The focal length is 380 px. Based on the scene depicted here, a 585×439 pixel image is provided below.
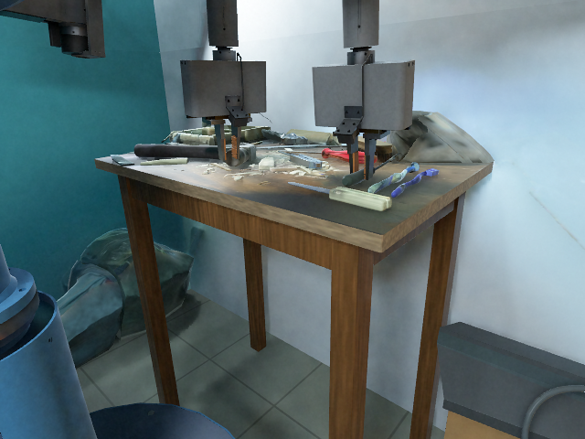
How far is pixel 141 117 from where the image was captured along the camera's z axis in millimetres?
1363

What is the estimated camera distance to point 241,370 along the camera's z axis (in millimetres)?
1210

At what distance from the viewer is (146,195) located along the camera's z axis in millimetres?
783

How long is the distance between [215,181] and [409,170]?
31.1cm

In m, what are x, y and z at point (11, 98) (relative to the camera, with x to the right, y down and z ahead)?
(-0.799, -0.344, 1.069)

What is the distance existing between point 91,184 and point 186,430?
3.040 feet

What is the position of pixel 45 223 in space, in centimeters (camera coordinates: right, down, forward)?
(-79.0, 1.3, 120.2)

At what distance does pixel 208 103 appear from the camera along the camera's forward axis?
23.37 inches

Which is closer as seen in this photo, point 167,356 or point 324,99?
point 324,99

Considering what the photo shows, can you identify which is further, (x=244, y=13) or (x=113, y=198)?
(x=113, y=198)

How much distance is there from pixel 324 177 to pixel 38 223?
1.031 m

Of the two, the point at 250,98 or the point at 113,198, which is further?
the point at 113,198

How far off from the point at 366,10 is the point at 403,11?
376 mm

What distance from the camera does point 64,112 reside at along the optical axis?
3.859 ft

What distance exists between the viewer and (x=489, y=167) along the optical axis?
0.694 m

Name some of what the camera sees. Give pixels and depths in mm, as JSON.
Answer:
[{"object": "crumpled grey strip", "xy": [297, 140], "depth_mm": 919}, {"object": "blue toothbrush", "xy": [396, 179], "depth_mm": 569}]

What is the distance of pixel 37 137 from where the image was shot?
3.732ft

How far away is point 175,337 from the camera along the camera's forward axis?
4.523 ft
